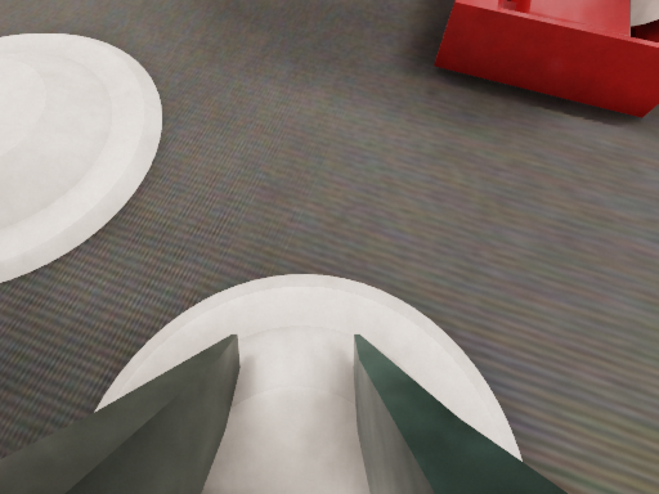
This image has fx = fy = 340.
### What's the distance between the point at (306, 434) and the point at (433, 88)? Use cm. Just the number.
13.4

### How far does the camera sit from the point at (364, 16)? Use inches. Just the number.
6.2

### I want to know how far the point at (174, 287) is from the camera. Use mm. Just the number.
106

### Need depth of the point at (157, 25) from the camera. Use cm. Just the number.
15.3

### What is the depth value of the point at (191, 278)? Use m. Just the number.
0.107

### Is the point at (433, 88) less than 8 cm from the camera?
No

